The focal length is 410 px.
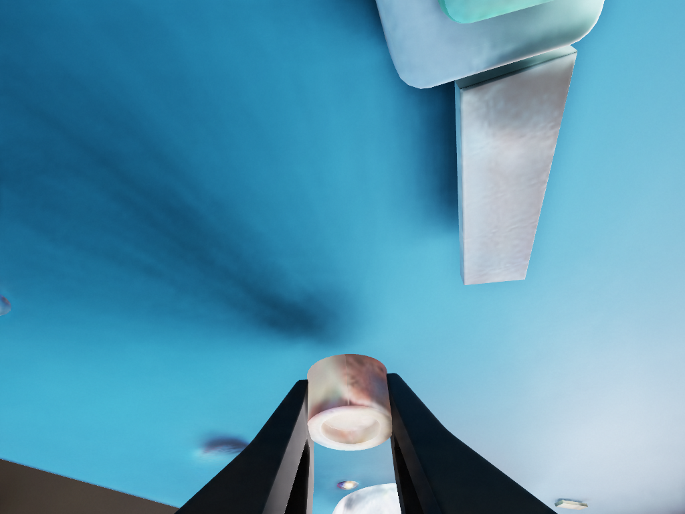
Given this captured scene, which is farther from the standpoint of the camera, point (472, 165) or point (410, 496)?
point (410, 496)

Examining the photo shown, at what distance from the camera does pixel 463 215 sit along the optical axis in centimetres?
7.6

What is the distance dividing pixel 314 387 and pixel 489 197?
62 millimetres

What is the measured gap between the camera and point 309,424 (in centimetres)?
10.0

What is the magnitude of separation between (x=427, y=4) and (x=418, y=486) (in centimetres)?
7.3

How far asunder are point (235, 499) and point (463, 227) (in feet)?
0.194

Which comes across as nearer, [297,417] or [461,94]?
[461,94]

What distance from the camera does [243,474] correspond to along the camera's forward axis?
0.219 ft

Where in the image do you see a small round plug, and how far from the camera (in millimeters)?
(333,403), 97 millimeters

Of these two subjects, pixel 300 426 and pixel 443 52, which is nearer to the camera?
pixel 443 52

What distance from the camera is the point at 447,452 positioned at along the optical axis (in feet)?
0.225

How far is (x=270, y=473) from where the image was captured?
2.62 inches

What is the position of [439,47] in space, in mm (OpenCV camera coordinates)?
(12, -26, 52)

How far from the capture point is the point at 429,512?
0.208ft

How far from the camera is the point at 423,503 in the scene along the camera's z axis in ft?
0.223

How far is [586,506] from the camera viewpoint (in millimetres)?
232

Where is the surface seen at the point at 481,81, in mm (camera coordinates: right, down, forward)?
(20, -25, 60)
